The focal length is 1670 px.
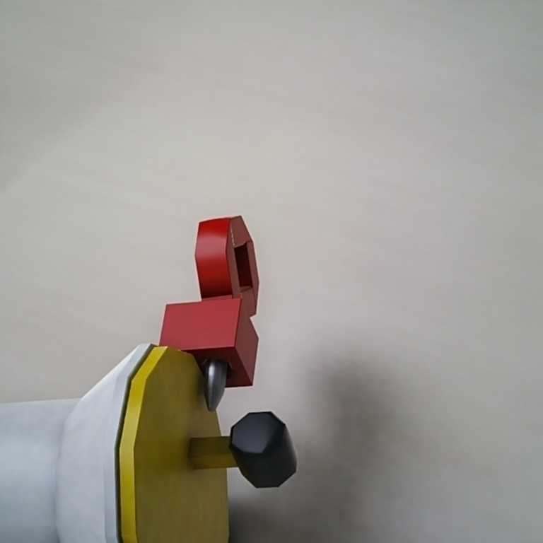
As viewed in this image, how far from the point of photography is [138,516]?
1.242 feet

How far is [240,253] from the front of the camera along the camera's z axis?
18.14 inches

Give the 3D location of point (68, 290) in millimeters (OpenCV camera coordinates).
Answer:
(-61, 6, 501)

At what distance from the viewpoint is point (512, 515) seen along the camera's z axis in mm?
452

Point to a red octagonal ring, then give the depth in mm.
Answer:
(225, 273), 442 mm

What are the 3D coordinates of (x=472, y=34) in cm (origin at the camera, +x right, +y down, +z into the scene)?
(6.9, -8.1, 56.9)

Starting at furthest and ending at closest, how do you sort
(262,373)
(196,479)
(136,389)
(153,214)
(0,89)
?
(0,89), (153,214), (262,373), (196,479), (136,389)

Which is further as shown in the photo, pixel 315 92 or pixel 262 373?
pixel 315 92

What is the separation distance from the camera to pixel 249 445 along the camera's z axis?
407mm

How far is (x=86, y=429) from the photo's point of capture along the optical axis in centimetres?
39.3

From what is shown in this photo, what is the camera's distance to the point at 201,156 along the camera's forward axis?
21.06 inches

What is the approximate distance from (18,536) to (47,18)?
234mm

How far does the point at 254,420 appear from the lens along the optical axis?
1.351 ft

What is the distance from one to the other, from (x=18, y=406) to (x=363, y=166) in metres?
0.161

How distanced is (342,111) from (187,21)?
0.068 metres

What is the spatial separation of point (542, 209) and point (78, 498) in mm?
198

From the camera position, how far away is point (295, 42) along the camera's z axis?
0.567 meters

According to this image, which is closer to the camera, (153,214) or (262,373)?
(262,373)
